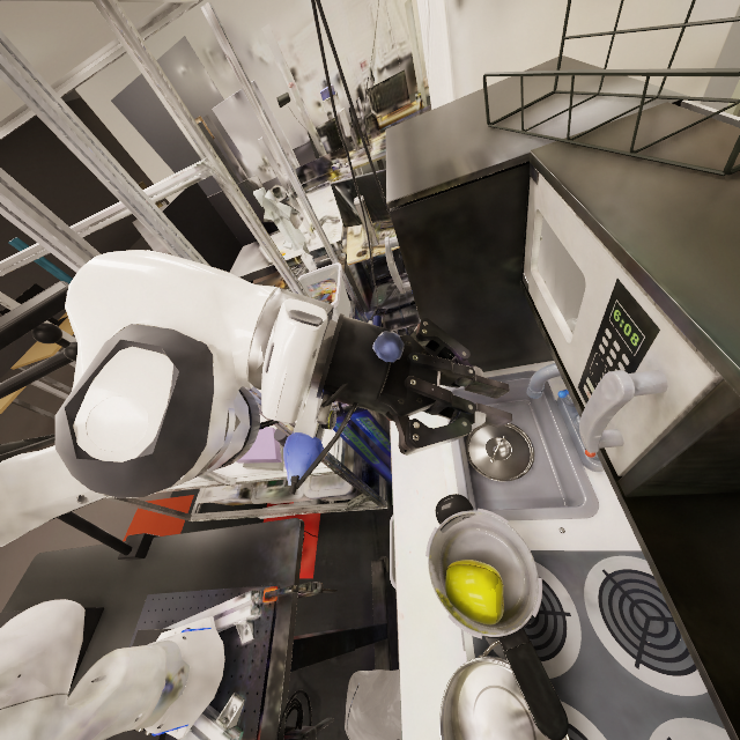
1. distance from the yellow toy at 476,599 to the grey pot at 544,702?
Somewhere around 88 mm.
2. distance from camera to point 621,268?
Somewhere near 184 mm.
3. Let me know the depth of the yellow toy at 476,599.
I'd estimate 336 mm.
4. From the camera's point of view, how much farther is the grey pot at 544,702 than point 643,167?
That's about 49 mm.
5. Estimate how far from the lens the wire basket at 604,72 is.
It's roughly 213 mm from the lens.
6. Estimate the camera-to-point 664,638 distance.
I'd say 313 mm.
